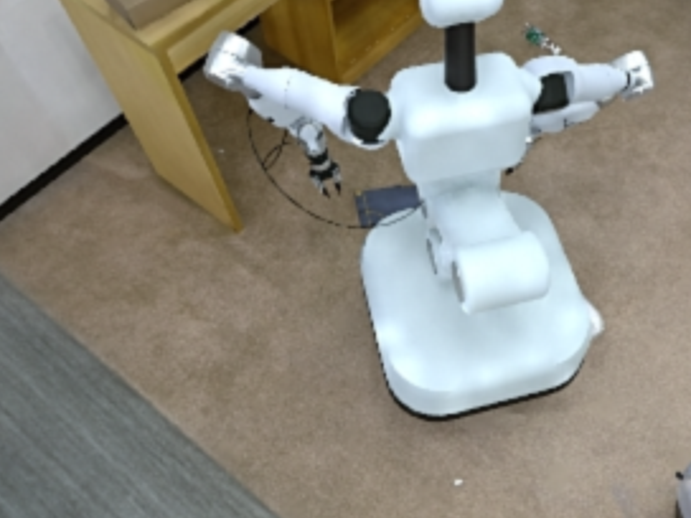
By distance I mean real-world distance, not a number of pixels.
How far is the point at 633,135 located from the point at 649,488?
1269mm

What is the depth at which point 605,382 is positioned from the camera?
191.4cm

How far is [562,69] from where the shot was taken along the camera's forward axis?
150.2 cm

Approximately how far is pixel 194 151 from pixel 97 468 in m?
0.920

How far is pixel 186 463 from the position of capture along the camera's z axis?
6.410 ft

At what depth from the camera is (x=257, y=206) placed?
7.790ft

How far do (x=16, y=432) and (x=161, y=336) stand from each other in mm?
459

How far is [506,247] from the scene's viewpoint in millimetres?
1448

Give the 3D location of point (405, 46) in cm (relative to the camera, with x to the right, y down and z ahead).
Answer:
(26.6, -82.6, 269.2)

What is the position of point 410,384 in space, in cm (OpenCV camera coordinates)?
(18.4, 32.4, 171.8)

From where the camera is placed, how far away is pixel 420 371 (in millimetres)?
1710

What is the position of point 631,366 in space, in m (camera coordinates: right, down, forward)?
(0.879, 0.327, 1.927)

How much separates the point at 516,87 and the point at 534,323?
0.619 meters

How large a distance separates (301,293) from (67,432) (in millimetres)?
762

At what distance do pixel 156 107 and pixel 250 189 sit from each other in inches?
20.37

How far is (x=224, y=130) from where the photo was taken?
2560mm

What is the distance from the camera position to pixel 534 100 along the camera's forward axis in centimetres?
151.0

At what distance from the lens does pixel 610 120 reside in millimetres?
2407
